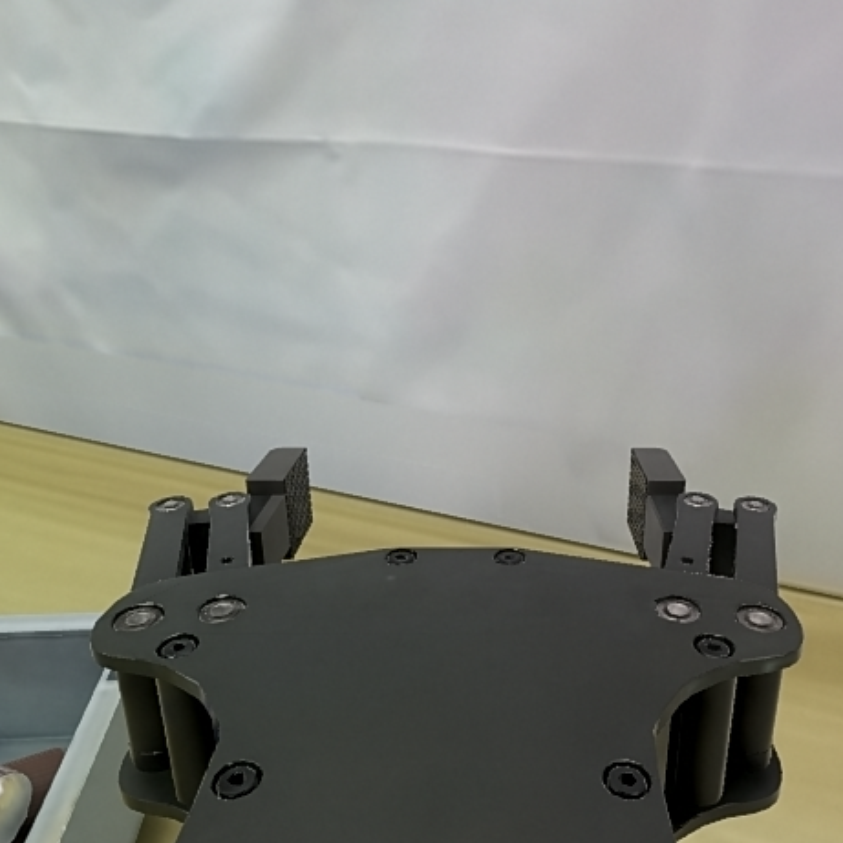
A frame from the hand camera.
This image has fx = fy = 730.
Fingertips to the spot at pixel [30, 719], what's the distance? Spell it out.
Three hundred five millimetres.
